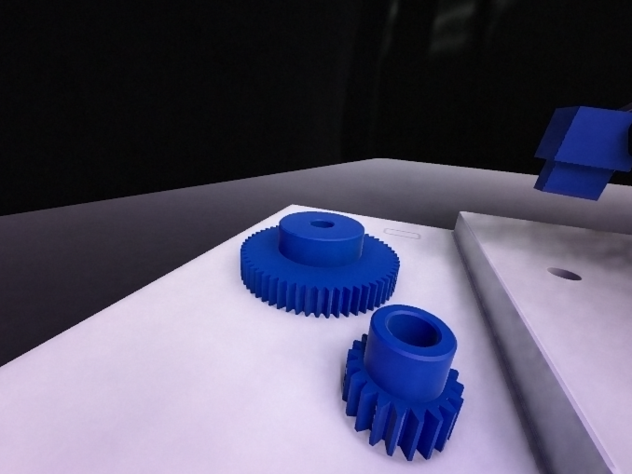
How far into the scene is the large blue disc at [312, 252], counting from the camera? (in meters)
0.093 m.

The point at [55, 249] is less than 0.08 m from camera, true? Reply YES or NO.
NO.

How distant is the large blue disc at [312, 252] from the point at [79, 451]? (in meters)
0.069 m.

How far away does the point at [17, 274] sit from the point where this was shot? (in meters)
0.104 m.

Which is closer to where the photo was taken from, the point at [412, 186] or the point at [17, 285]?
The point at [17, 285].

